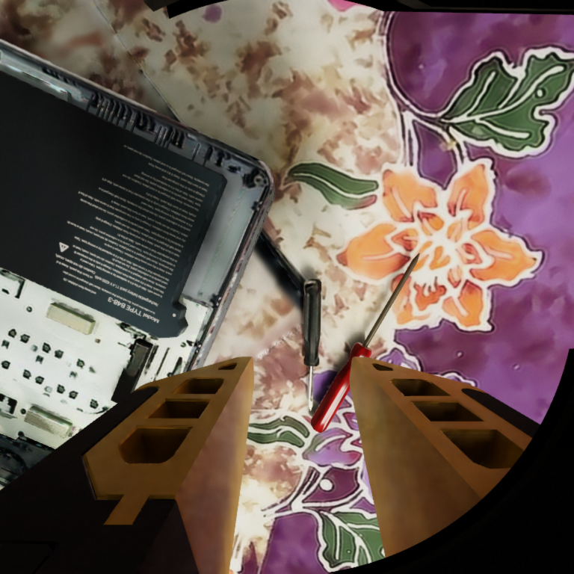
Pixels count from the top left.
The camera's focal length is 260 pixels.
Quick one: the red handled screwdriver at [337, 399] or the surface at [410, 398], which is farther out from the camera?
The red handled screwdriver at [337, 399] is further.
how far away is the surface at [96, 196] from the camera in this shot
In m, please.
Approximately 0.125 m.
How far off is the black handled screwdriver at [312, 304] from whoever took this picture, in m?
0.147 m, roughly.
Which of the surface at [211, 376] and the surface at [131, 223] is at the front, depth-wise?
The closer one is the surface at [211, 376].
